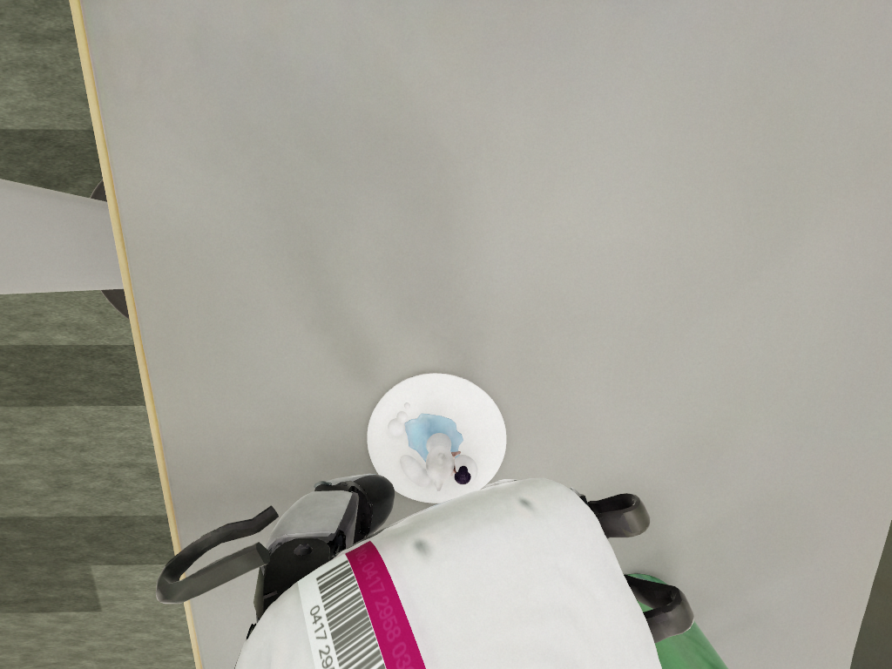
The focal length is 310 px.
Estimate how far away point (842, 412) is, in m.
0.246
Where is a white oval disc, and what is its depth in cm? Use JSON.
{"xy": [408, 424], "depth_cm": 23.6}
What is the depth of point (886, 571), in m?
0.405
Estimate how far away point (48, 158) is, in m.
0.911
